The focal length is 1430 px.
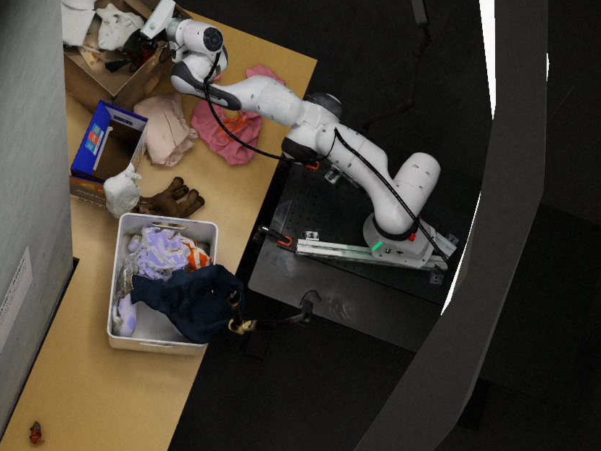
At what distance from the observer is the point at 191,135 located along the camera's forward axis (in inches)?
174.98

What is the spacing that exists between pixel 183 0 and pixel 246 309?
4.089 ft

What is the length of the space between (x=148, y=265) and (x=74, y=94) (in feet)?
2.075

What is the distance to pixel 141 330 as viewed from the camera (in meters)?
4.248

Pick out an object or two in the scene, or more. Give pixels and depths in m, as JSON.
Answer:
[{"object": "navy blue cloth", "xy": [193, 303], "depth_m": 4.107}, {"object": "pale pink cloth", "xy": [175, 132], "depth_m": 4.399}, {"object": "brown plush animal", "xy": [170, 205], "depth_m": 4.336}]

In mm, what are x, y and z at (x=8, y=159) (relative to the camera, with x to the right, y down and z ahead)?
(-569, -129, 2778)

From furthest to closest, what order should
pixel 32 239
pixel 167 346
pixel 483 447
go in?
pixel 483 447 → pixel 167 346 → pixel 32 239

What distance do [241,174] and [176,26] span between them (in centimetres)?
55.0

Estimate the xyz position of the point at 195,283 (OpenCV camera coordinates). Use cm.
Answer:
(-30.4, 16.9, 412.4)

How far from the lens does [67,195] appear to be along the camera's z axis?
3.692 m

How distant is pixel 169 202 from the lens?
4338mm

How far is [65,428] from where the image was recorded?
13.543 feet

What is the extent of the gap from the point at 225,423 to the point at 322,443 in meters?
0.345

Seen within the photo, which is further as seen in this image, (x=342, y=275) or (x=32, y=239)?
(x=342, y=275)

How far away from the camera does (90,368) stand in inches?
165.12

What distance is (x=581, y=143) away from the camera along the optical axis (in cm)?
548.9

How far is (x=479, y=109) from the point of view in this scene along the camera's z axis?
17.976 feet
